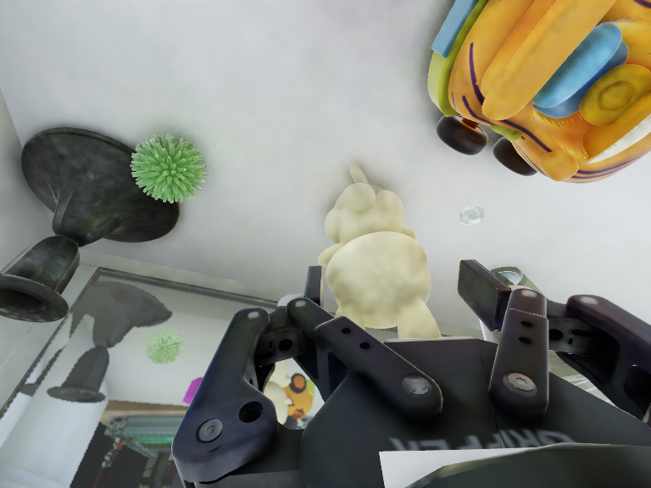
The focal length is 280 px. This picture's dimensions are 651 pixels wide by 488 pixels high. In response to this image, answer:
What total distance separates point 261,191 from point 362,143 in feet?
0.26

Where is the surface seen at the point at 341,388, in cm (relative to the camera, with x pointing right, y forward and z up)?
(0.4, 7.9, -4.0)

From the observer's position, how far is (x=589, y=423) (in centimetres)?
6.5

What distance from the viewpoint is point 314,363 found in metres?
0.11

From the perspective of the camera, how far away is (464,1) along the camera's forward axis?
0.384 ft

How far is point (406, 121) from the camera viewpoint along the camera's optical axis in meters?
0.17

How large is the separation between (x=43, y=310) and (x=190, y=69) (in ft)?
0.48

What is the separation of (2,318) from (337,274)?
0.23 meters

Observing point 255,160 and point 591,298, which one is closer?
point 591,298

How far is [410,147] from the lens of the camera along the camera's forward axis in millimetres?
186

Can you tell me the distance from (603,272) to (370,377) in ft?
1.14

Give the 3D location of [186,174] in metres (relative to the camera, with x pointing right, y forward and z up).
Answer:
(-0.079, 0.162, 0.040)

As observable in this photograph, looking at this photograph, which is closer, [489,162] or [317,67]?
[317,67]

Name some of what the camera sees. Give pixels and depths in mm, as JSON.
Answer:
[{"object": "yellow bunny toy", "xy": [396, 279], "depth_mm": 142}, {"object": "green spiky ball", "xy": [166, 166], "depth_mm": 156}]

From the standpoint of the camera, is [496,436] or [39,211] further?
[39,211]

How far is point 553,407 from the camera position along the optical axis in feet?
0.23

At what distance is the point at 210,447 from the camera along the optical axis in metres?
0.06

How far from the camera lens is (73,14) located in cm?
13.3
